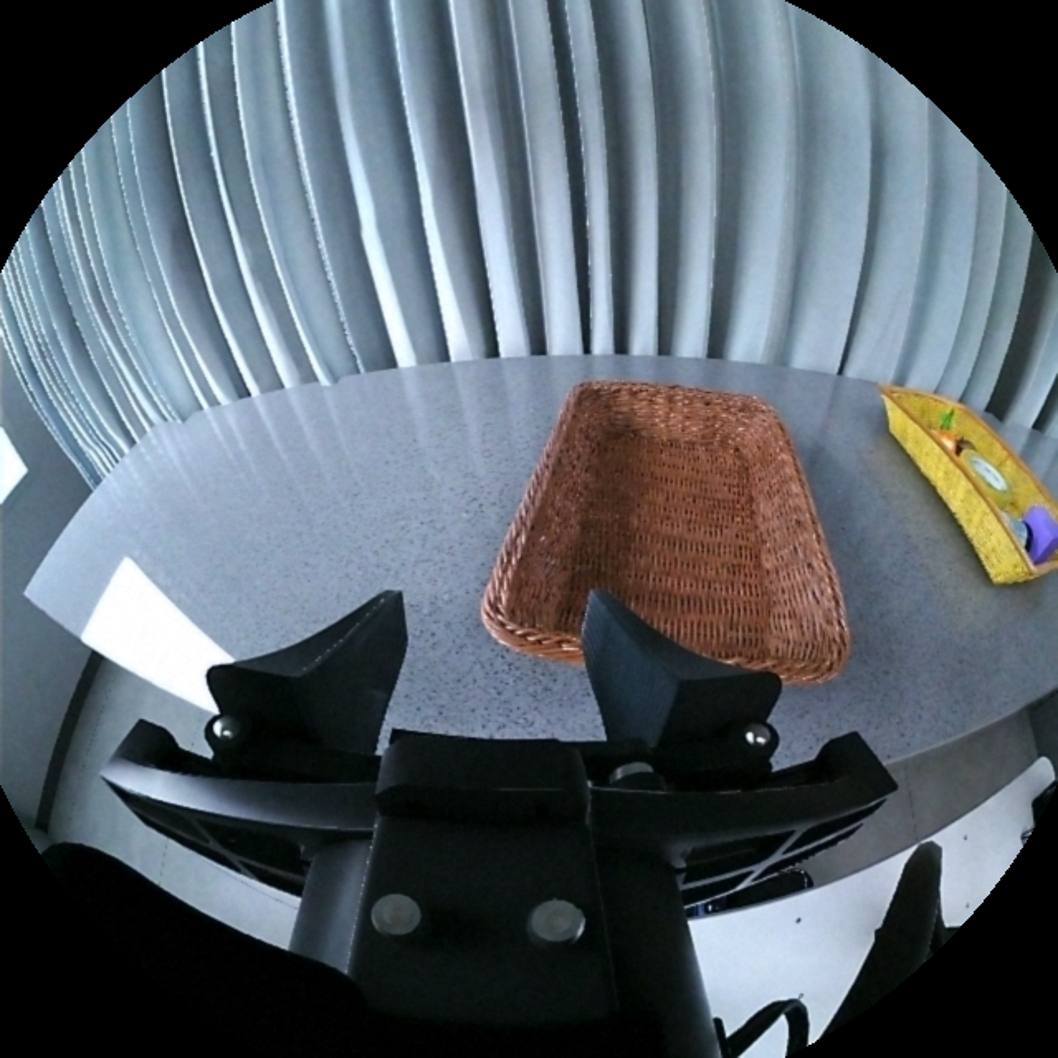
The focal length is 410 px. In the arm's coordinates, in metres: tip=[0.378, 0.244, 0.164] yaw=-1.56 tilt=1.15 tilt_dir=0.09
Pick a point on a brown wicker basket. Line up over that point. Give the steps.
Brown wicker basket: at (655, 462)
Spot straight below the gripper: (537, 737)
Offset right in the picture ≈ 0.135 m
Offset up in the picture ≈ 0.262 m
Picture right, in the arm's axes = (cos(yaw), sin(yaw)) = (cos(-1.56), sin(-1.56)) = (0.011, -1.000)
Picture up, in the arm's axes = (-sin(yaw), cos(yaw)) = (1.000, 0.011)
Move = offset right * picture right + offset up * picture up = 0.135 * (0.011, -1.000) + 0.262 * (1.000, 0.011) = (0.263, -0.132) m
New position = tip + move = (0.378, 0.244) + (0.263, -0.132) = (0.641, 0.112) m
Length of the move = sqrt(0.263^2 + (-0.132)^2) = 0.294 m
Lined up already (within 0.02 m)? 0.294 >= 0.02, so no
